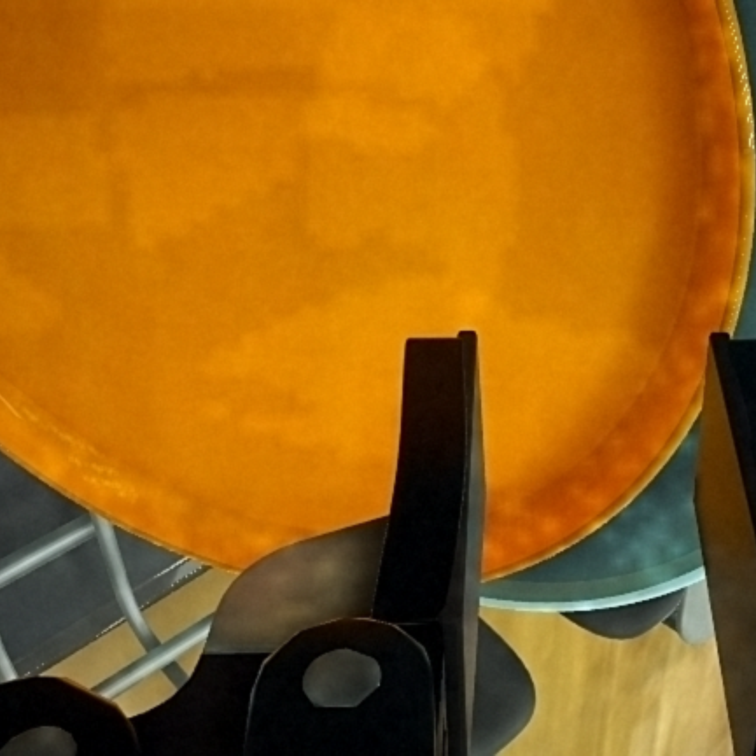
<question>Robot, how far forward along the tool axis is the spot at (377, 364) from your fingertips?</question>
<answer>approx. 2.5 in</answer>
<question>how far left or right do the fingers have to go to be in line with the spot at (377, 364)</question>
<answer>1.3 in to the left</answer>
